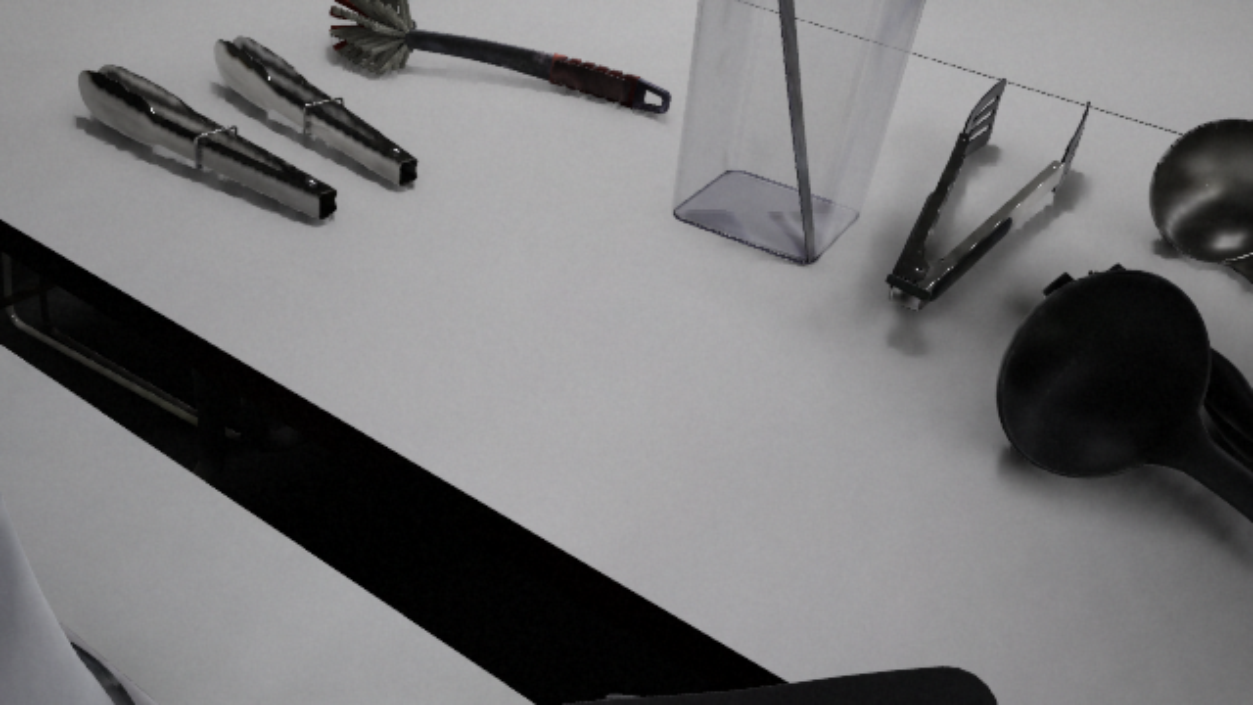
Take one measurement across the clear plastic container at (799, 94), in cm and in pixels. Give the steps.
Actual span ≈ 12.1 cm
Opposite edges: (685, 109), (884, 135)
Span in the image = sqrt((884 - 685)^2 + (135 - 109)^2) = 201 px
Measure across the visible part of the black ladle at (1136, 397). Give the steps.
Actual span ≈ 8.8 cm
Opposite edges: (1118, 473), (1165, 278)
Span in the image = sqrt((1165 - 1118)^2 + (473 - 278)^2) = 201 px
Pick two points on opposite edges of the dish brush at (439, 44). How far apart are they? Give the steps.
Actual span ≈ 20.8 cm
Opposite edges: (329, 29), (608, 67)
Span in the image = sqrt((608 - 329)^2 + (67 - 29)^2) = 282 px
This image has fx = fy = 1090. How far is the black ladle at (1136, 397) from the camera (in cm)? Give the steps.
Distance from the camera = focal length * actual span / span in the image = 1090 * 8.8 / 201 = 47.7 cm
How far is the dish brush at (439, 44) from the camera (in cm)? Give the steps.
Distance from the camera = focal length * actual span / span in the image = 1090 * 20.8 / 282 = 80.4 cm
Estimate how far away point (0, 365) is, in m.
0.432
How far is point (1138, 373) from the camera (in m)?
0.501
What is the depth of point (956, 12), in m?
1.179
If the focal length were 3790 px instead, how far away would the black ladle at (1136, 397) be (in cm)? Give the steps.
Distance from the camera = focal length * actual span / span in the image = 3790 * 8.8 / 201 = 165.9 cm
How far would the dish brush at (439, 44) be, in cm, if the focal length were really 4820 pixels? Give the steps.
Distance from the camera = focal length * actual span / span in the image = 4820 * 20.8 / 282 = 355.5 cm
